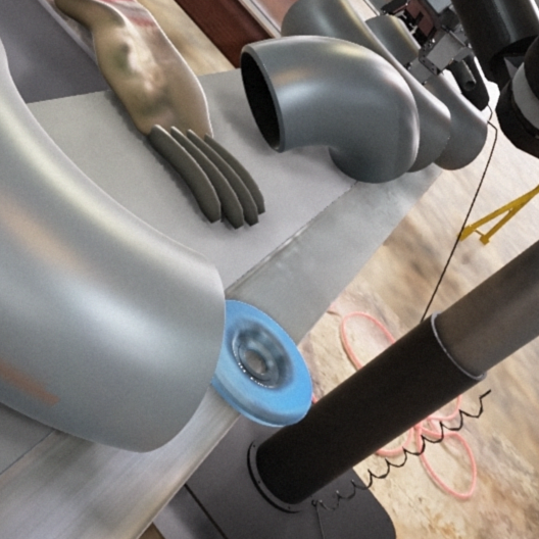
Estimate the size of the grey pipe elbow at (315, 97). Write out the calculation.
Real span ≈ 21.7 cm
Edge pixels: (241, 71), (419, 134)
Span in the image = √((419 - 241)² + (134 - 71)²) = 189 px
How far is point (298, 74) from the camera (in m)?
0.705
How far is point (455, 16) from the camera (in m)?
1.042
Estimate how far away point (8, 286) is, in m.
0.303
